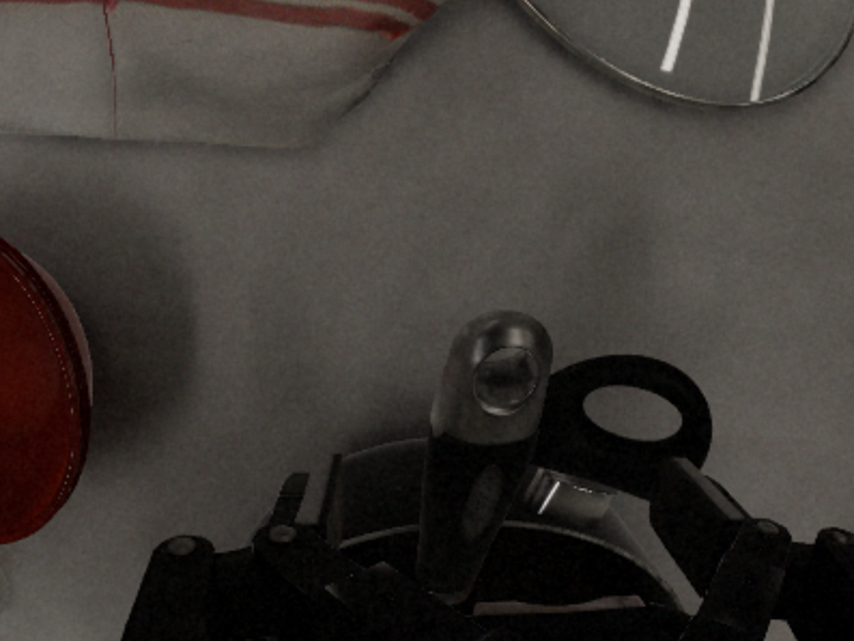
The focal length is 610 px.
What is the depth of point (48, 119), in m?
0.24
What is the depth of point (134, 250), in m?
0.27
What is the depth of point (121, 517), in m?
0.32
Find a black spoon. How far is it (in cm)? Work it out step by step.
Position in the image: (465, 489)
Edges: (426, 444), (526, 469)
Apparent size = √((526 - 426)² + (469 - 444)²) = 103 px
Physical size ≈ 2.8 cm
Distance = focal length · physical size / apparent size = 610 · 2.8 / 103 = 16.6 cm
